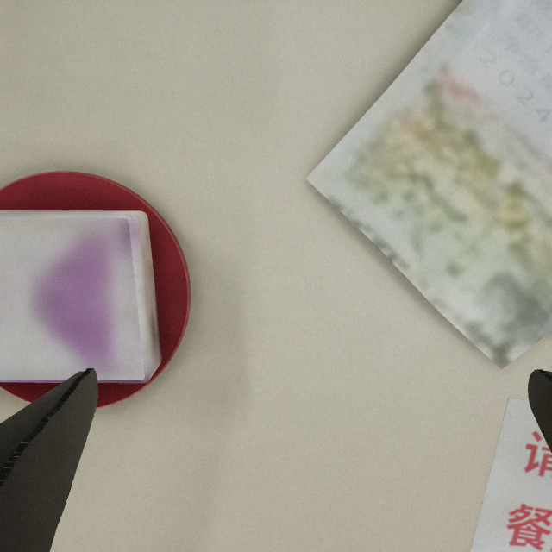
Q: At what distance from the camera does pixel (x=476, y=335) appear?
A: ~233mm
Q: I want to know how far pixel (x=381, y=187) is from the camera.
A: ~223mm
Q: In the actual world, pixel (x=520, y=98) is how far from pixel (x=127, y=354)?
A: ~161mm
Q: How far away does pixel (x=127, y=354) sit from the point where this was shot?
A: ~209mm
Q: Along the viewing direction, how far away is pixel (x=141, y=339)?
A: ~208mm
